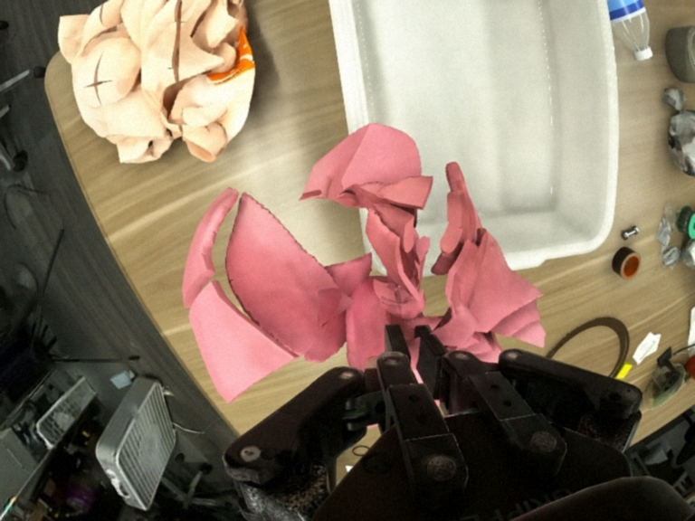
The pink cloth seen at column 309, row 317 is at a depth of 19.4 cm.
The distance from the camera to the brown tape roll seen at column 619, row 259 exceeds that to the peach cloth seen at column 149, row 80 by 14.9 cm.
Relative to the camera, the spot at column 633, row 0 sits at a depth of 21.8 cm.
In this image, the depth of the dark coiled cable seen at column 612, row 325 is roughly 46.0 cm.
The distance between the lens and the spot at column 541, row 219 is 35.9 cm.
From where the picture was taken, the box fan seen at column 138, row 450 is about 116.6 cm away.
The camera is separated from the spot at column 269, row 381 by 49.5 cm.
